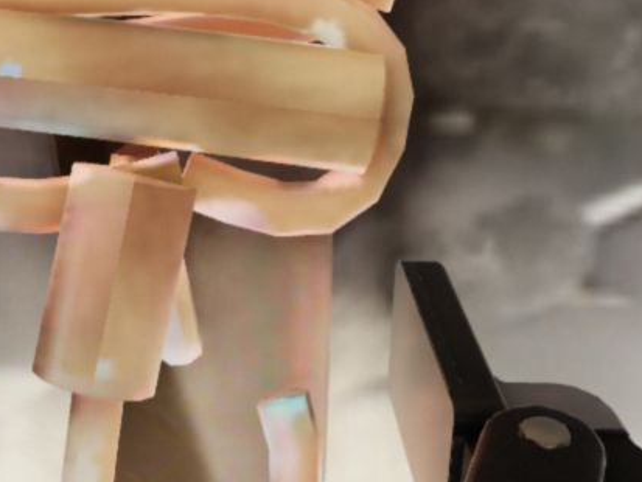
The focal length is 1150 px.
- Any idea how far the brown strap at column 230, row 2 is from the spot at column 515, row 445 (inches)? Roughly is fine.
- around 2 in
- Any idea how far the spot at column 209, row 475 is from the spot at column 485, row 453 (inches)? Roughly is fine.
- around 3 in
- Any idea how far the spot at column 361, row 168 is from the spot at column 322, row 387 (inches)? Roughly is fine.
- around 2 in
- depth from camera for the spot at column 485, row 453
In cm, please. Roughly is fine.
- around 12 cm
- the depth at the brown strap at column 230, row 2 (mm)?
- around 128 mm
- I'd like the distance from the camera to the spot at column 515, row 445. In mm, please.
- around 117 mm
